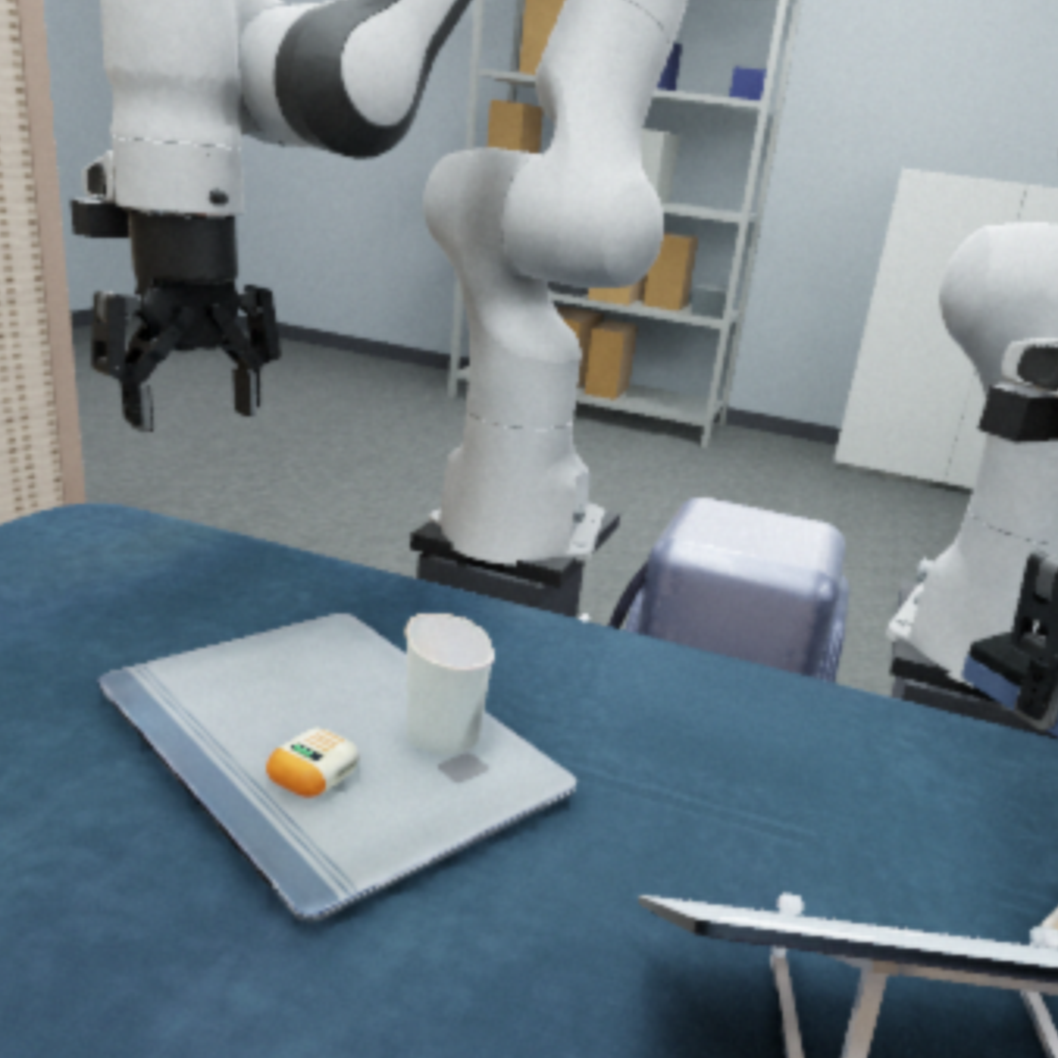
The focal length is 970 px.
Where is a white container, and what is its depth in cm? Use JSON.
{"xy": [446, 652], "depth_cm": 71.0}
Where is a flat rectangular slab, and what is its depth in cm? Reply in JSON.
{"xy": [295, 687], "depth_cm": 73.0}
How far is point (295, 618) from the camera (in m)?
0.858
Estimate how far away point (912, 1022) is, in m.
0.525
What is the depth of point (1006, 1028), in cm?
52.9
